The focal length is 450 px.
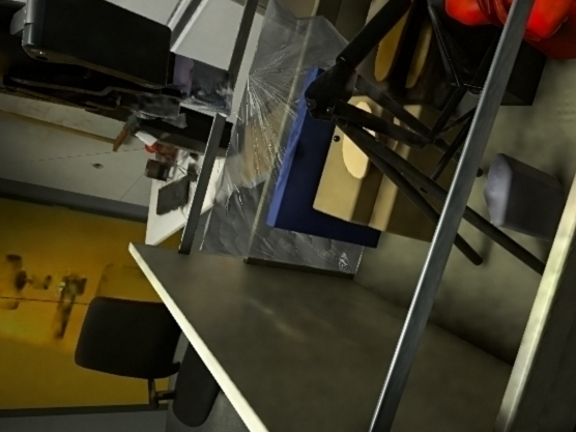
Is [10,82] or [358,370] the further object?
[358,370]

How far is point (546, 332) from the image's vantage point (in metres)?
0.23

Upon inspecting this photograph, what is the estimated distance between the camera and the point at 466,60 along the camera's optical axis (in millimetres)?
391

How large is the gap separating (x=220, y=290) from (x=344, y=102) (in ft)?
0.60

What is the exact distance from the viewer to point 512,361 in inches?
15.60

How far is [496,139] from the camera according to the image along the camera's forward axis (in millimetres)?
448

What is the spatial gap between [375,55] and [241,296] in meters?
0.27

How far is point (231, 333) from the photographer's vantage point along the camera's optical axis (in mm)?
290

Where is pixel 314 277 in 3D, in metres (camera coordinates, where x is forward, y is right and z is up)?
(0.536, 0.031, -0.073)

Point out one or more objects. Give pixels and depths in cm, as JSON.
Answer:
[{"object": "small block", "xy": [542, 208], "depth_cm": 36.3}, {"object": "small black tripod", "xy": [332, 98], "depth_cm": 31.9}]

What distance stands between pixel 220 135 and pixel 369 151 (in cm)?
17.4

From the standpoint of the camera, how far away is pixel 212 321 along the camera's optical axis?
0.30m

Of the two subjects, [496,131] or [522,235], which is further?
[496,131]

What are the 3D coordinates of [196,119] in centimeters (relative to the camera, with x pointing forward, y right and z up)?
(167.4, -34.5, 36.3)

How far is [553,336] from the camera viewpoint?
0.769 ft

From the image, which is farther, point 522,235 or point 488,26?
point 522,235

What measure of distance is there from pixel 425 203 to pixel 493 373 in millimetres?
146

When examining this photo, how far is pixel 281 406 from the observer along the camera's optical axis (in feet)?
0.71
